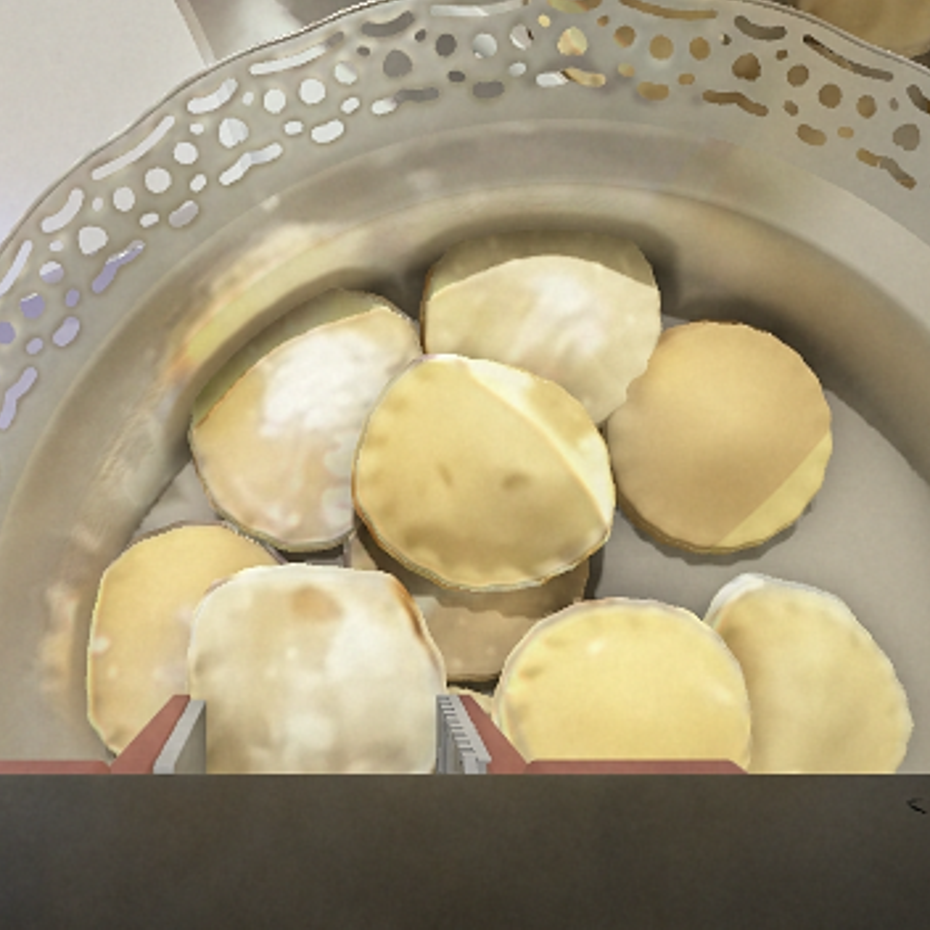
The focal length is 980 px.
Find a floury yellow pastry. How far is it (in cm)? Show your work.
Pixel: (265, 479)
Opposite edges: (253, 535), (339, 288)
Apparent size = √((339 − 253)² + (535 − 288)²) = 262 px
Actual size ≈ 5.6 cm
Distance = focal length × actual size ÷ apparent size = 980 × 5.6 ÷ 262 = 20.9 cm
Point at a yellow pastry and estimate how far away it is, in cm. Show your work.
Pixel: (455, 500)
Opposite edges: (356, 449), (612, 508)
Apparent size = √((612 − 356)² + (508 − 449)²) = 263 px
Actual size ≈ 5.4 cm
Distance = focal length × actual size ÷ apparent size = 980 × 5.4 ÷ 263 = 20.1 cm
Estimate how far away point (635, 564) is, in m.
0.22
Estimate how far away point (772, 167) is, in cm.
19.6
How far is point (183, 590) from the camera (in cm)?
21.0
